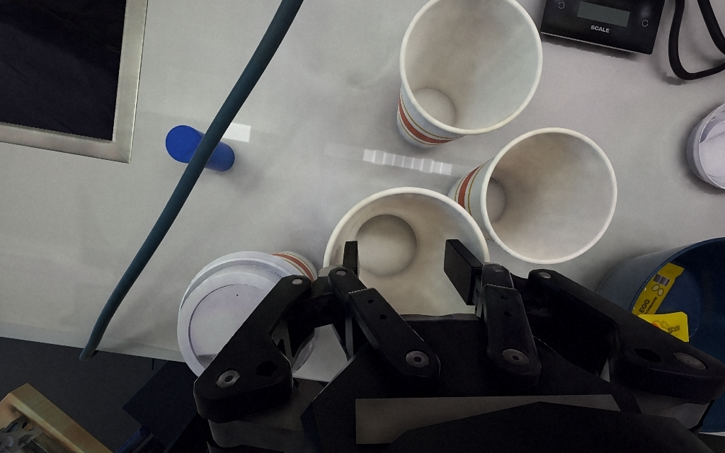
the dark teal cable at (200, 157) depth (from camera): 17.2 centimeters
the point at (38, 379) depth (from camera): 120.1 centimeters
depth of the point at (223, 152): 25.8 centimeters
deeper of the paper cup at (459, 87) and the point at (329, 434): the paper cup at (459, 87)
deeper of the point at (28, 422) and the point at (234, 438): the point at (28, 422)
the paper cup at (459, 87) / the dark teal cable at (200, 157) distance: 22.4 centimeters
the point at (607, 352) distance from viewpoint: 9.9 centimeters
